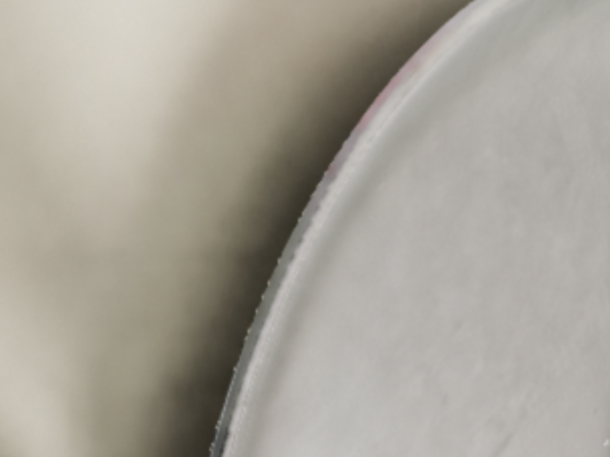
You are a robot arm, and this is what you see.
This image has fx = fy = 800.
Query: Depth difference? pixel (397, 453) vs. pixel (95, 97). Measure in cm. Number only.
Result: 5.7
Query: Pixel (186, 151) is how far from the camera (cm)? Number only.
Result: 11.3
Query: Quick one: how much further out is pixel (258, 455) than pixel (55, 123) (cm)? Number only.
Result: 3.0
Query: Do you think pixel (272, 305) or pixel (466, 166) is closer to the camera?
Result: pixel (272, 305)
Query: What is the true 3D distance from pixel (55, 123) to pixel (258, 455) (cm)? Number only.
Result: 6.3
